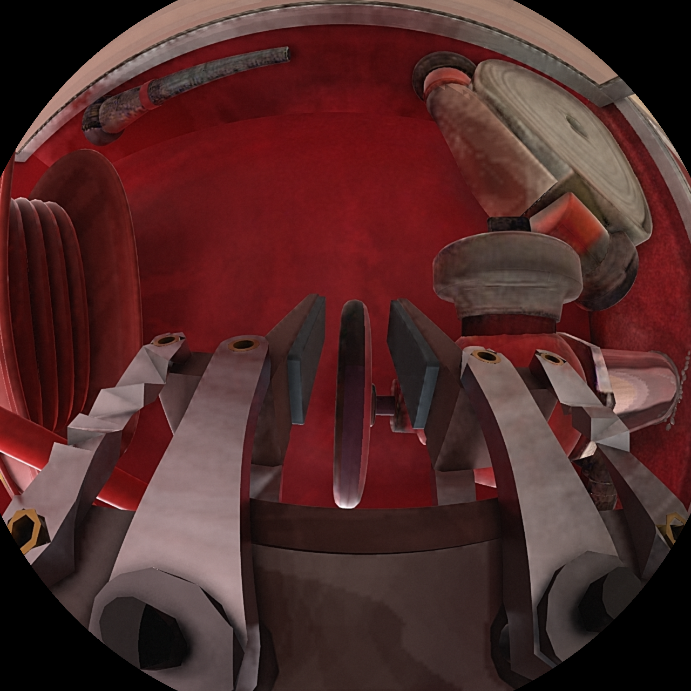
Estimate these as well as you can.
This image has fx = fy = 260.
I'm trying to aim at the rolled fire hose @ (524,114) — tell me the sideways and up/down shift.
1. 15 cm left; 17 cm up 2. 15 cm right; 17 cm up 3. 15 cm right; 17 cm down 4. 15 cm left; 17 cm down
2

find the forward offset of the grey fire nozzle @ (230,69) from the fingertips along the gripper's axis
1. 32 cm 2. 10 cm 3. 18 cm 4. 58 cm
3

Before grasping the spot at (309,452), does the gripper need to go left?
1. Yes 2. No
1

